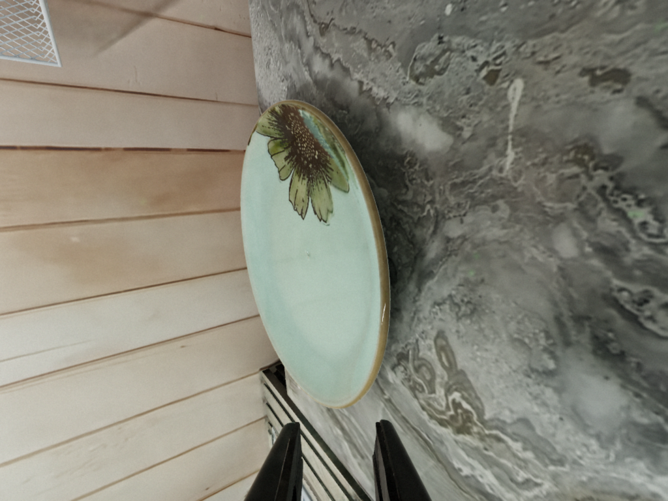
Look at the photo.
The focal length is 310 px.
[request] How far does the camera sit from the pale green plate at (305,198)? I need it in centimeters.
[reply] Approximately 21.5 cm.
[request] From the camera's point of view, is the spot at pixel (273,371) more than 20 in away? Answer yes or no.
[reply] No.
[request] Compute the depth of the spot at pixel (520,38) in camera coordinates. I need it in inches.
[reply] Approximately 3.9 in.
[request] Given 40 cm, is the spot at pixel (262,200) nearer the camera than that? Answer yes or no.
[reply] Yes.
